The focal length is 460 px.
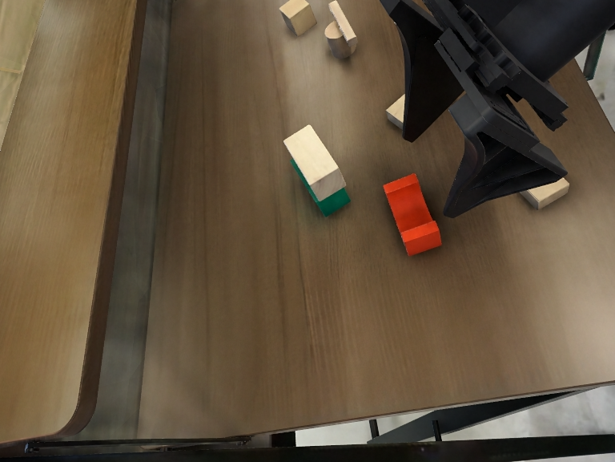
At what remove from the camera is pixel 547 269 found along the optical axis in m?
0.358

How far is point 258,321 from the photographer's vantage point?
42.4 centimetres

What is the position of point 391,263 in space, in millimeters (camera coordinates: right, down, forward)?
(73, 28, 404)

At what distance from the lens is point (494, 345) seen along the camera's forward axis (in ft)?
1.138

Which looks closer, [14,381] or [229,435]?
[14,381]

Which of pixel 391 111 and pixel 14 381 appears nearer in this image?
pixel 14 381

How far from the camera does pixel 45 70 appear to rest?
49.8 centimetres

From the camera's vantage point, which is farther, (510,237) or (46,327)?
(510,237)

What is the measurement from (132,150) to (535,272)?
0.446 meters

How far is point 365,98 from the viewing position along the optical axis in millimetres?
497

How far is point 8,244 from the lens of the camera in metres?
0.390

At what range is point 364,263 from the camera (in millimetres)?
413

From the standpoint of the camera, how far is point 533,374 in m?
0.330

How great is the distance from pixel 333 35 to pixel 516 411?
1.401 ft

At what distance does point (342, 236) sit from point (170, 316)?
0.618 feet

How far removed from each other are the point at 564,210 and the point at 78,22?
1.748 feet

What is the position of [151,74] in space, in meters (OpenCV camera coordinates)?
(-0.209, -0.210, 0.623)
